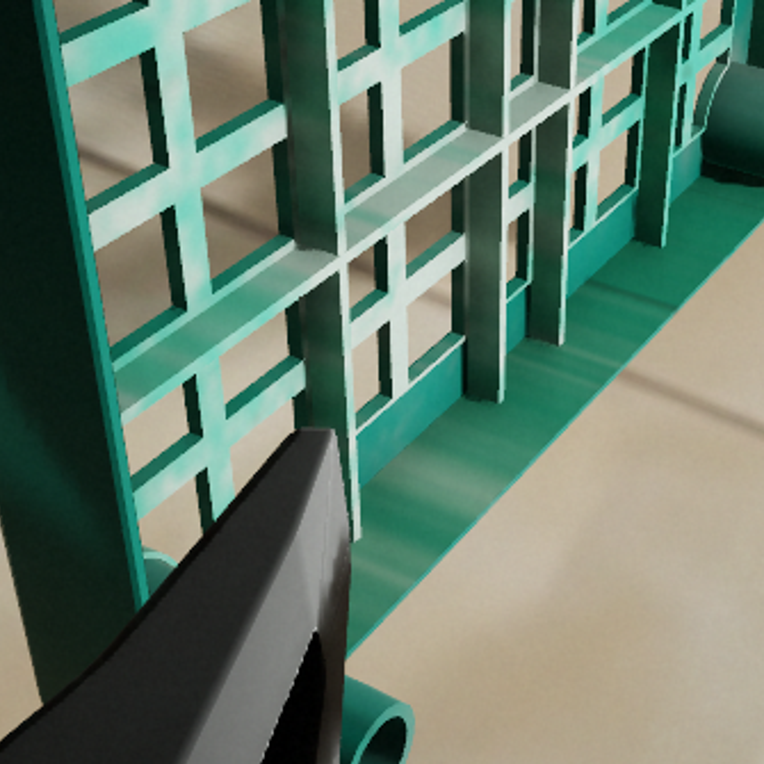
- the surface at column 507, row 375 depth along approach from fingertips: 12.7 centimeters
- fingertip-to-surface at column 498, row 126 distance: 13.5 centimeters
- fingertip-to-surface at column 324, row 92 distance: 9.9 centimeters
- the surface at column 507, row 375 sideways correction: left by 1.6 centimeters
